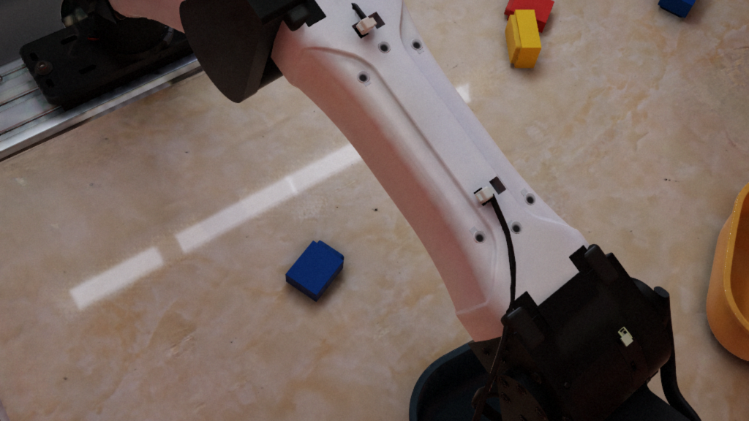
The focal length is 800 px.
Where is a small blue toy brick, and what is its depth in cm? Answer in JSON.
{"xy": [303, 272], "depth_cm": 66.4}
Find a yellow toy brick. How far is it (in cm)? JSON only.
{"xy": [529, 45], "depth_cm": 77.3}
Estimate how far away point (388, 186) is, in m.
0.402
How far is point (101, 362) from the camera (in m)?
0.634
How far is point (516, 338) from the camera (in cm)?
35.8
